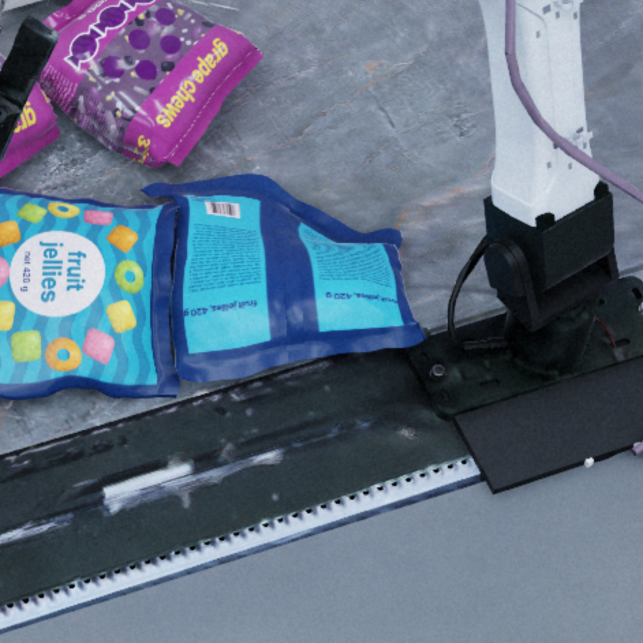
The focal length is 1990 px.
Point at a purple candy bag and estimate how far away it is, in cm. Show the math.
Position in the image: (137, 77)
Edge pixels: (65, 6), (211, 119)
Apparent size = √((211 - 65)² + (119 - 6)²) = 185 px
Real size ≈ 15.6 cm
Distance = focal length · real size / apparent size = 1990 · 15.6 / 185 = 167.8 cm
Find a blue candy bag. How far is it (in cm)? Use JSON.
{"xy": [64, 281], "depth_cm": 147.2}
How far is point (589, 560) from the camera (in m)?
1.397
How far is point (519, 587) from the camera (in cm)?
138.2
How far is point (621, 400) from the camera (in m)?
1.474
